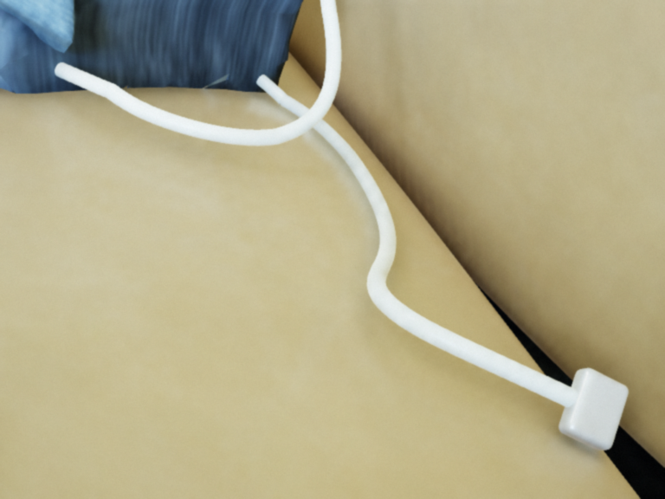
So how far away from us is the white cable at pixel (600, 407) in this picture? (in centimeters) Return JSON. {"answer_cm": 25.1}
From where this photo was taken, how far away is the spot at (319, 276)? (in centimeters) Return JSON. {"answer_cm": 28.2}
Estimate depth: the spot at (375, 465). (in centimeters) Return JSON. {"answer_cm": 21.6}
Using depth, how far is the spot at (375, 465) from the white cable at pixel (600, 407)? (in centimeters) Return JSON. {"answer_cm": 5.8}
